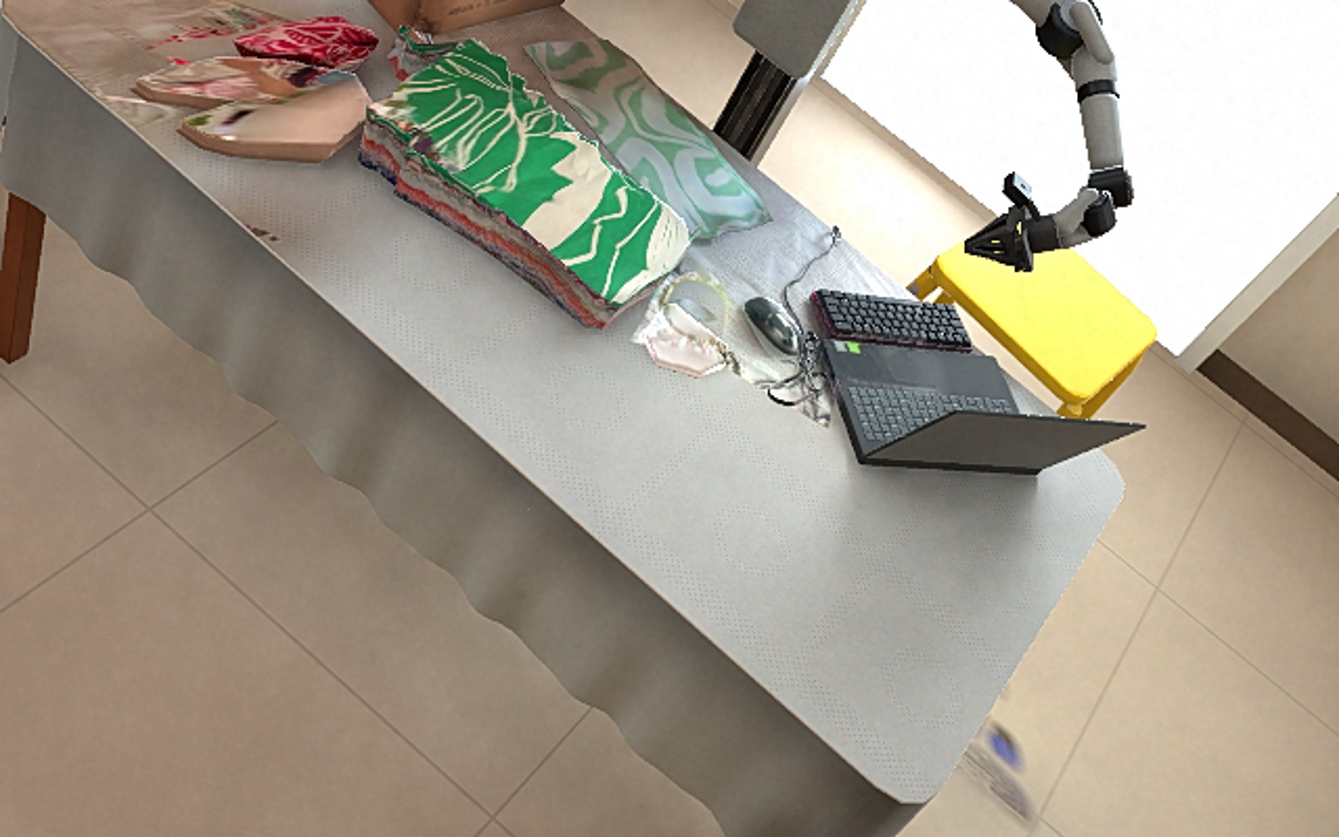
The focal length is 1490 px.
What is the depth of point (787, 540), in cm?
219.2
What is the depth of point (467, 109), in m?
2.30
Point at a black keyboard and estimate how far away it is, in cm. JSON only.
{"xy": [888, 325], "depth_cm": 254.1}
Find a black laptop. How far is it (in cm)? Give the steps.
Location: (900, 413)
Endpoints: (837, 401), (1135, 431)
Size in pixels = √((1135 - 837)² + (431 - 401)²) = 300 px
True size ≈ 46.2 cm
Depth = focal length × true size / size in pixels = 1490 × 46.2 / 300 = 229.5 cm
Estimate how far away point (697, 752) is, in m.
2.15
